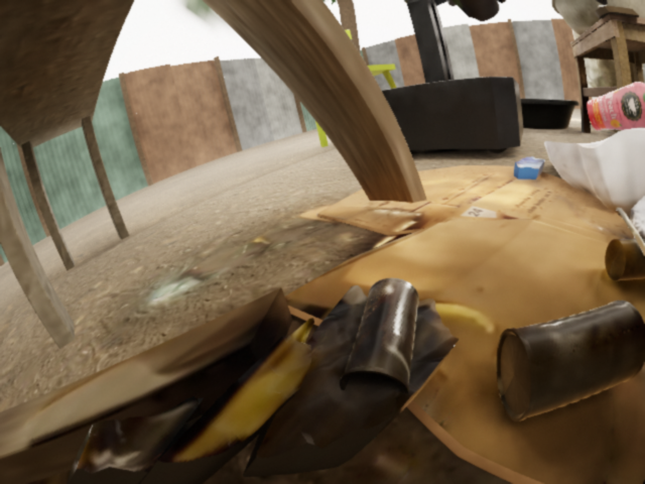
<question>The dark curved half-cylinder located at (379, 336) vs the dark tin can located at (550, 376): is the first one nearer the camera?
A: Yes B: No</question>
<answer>B</answer>
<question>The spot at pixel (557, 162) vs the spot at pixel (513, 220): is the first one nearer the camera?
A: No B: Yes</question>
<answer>A</answer>
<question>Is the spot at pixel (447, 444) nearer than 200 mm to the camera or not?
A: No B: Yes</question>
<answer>B</answer>
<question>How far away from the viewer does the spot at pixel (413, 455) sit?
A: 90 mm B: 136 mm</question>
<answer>B</answer>
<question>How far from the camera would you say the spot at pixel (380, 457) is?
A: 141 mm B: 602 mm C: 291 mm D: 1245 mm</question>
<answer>A</answer>
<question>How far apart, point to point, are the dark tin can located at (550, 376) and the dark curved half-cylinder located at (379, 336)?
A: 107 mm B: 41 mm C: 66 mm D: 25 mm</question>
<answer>A</answer>
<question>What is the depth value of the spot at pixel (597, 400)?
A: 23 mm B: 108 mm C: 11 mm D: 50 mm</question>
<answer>B</answer>
